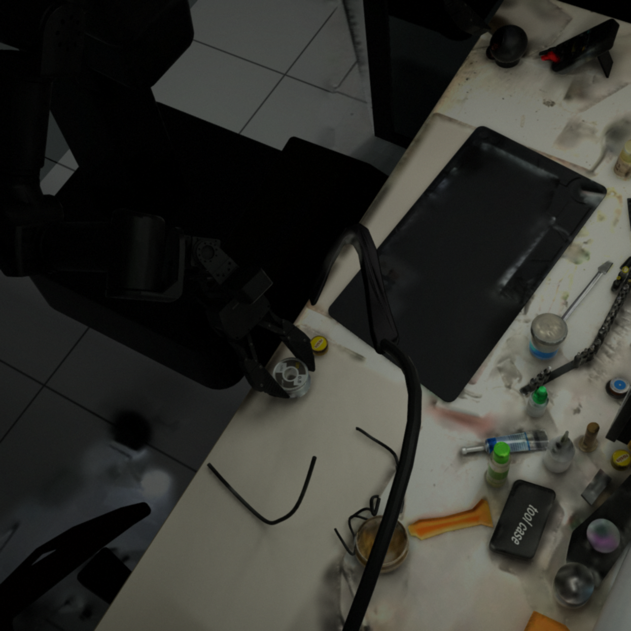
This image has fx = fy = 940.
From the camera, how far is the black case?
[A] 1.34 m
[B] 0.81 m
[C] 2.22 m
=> A
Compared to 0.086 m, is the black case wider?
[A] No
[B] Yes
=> A
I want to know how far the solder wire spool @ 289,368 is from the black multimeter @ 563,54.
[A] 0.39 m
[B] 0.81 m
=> B
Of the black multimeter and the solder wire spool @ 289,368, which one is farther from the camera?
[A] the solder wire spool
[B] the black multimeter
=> B
